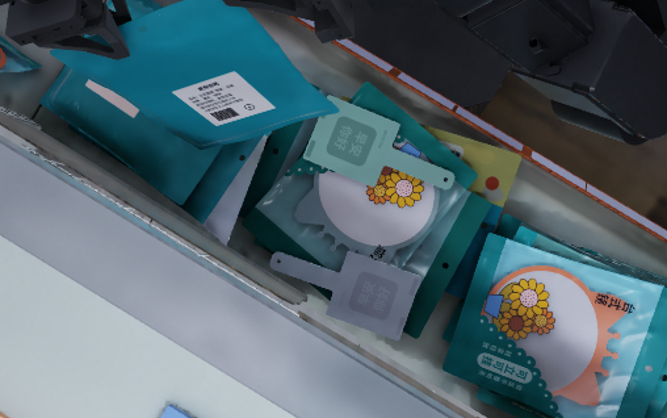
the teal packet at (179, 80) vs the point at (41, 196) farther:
the teal packet at (179, 80)
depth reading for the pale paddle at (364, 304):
97.0cm
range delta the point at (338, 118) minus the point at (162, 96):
16.3cm
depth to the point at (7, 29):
63.3cm
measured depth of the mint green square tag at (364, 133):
96.8cm
